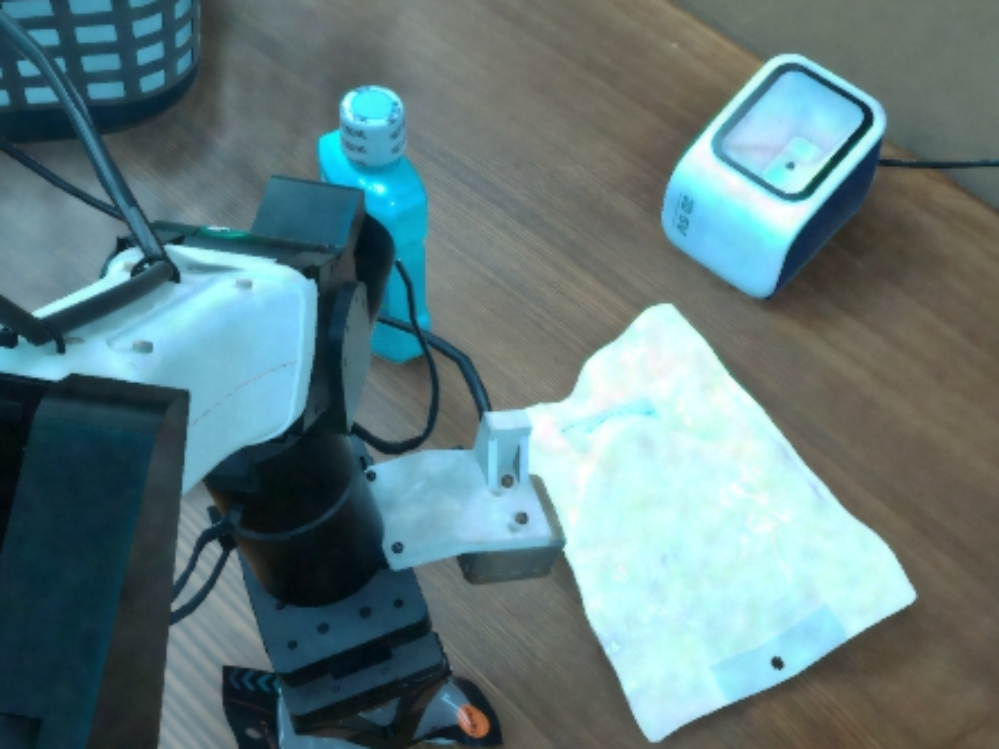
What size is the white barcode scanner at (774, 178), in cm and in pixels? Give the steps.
True size ≈ 13.9 cm
Edge pixels: (702, 263), (854, 85)
Apparent size = √((854 - 702)² + (263 - 85)²) = 234 px
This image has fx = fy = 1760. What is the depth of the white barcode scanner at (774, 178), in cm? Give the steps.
Distance from the camera = focal length · true size / apparent size = 1760 · 13.9 / 234 = 104.5 cm
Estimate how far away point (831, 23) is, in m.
1.139
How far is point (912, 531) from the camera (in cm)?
95.4
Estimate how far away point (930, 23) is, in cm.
107.5
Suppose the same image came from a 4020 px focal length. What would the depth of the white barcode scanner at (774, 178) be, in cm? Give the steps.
Distance from the camera = focal length · true size / apparent size = 4020 · 13.9 / 234 = 238.8 cm
